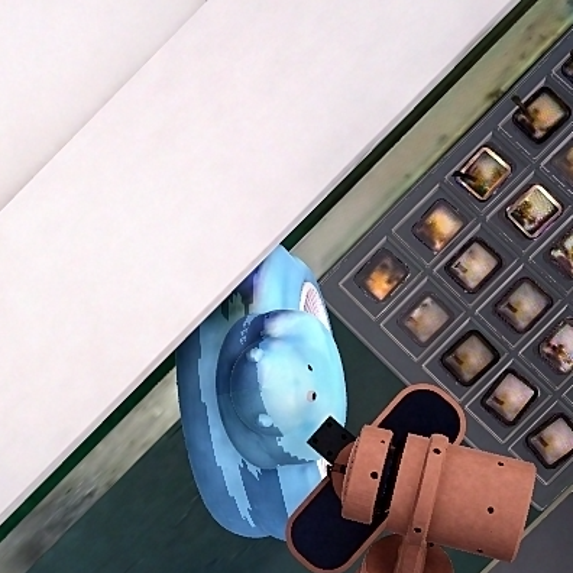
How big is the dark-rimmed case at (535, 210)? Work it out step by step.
Physical span ≈ 4.9 cm
Edges: (516, 229), (552, 194)
Apparent span = √((552 − 516)² + (229 − 194)²) = 50 px
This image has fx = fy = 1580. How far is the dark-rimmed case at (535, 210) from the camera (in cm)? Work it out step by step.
Depth = focal length × physical span / apparent span = 1580 × 4.9 / 50 = 154.8 cm
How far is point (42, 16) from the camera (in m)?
1.10
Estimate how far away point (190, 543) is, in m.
1.52
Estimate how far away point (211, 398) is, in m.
1.28
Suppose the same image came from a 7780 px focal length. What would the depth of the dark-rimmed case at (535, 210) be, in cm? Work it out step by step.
Depth = focal length × physical span / apparent span = 7780 × 4.9 / 50 = 762.4 cm
